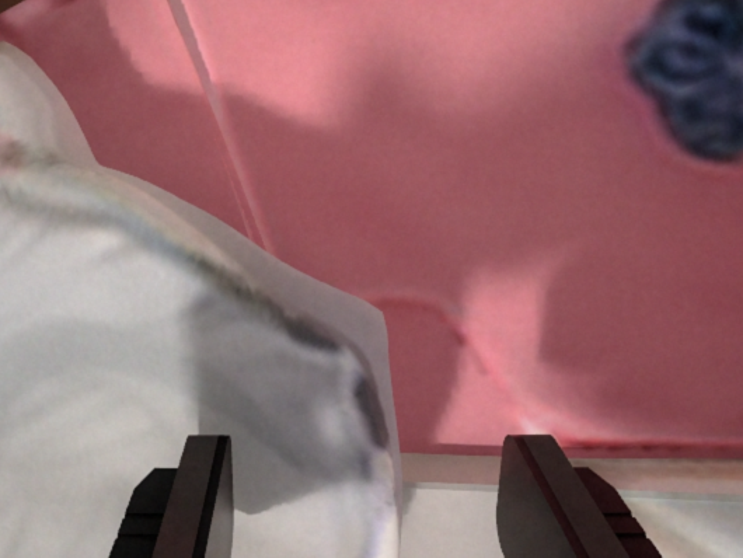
Operator: quick check: pixel <157, 466> left or right of the tool tip
Robot: Left, no doubt.
Operator: Would the gripper still be short of pixel <348, 51> after advancing 3 centimetres in the direction it points? Yes or no?
Robot: yes
Operator: Are my fingertips within 10 centimetres of pixel <603, 118>? Yes or no?
Robot: yes
Operator: How do I reposition the tool tip sideways and up or down so it's aimed at pixel <348, 51> in centimeters? Roughly is fine.
Robot: 0 centimetres left and 7 centimetres up to line up with pixel <348, 51>.
